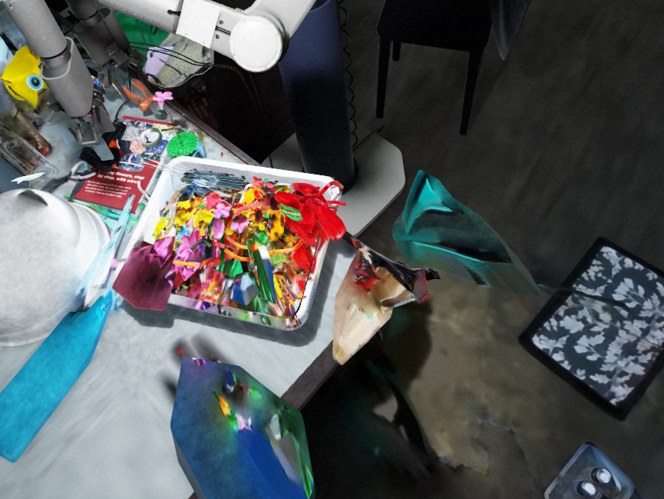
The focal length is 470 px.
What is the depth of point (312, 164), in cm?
158.7
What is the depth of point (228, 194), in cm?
93.8
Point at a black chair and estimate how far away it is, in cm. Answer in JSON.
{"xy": [477, 2], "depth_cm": 154.7}
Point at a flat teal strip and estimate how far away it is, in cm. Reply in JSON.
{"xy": [8, 414], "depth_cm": 83.2}
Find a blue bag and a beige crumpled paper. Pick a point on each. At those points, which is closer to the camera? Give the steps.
Blue bag: at (265, 463), depth ≈ 73.1 cm
Beige crumpled paper: at (362, 302), depth ≈ 85.0 cm
Compare the depths: 73.1 < 85.0
Closer: blue bag
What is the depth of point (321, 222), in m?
0.841
